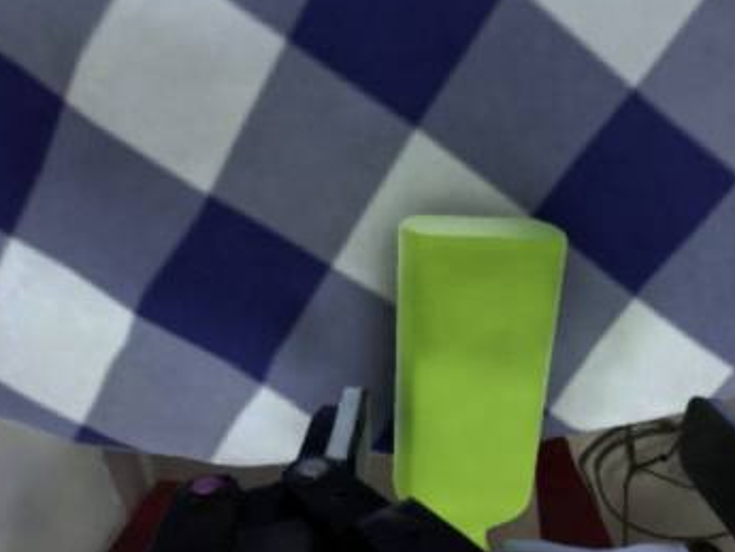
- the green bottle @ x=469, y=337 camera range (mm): 140
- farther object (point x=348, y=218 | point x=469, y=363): point x=348, y=218
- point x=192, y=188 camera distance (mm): 165
